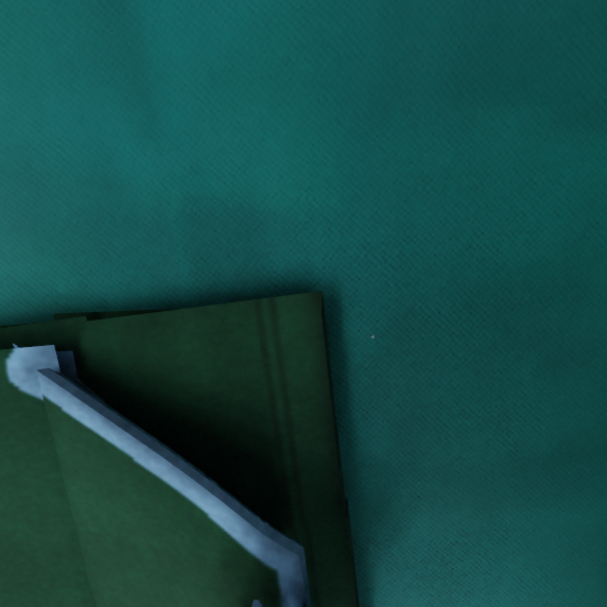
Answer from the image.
the point at (x=313, y=434)/the point at (x=375, y=562) closer to camera = the point at (x=313, y=434)
the point at (x=427, y=137) depth (from camera) = 132 millimeters
line length the point at (x=193, y=6) to the point at (x=49, y=158) = 56 millimeters
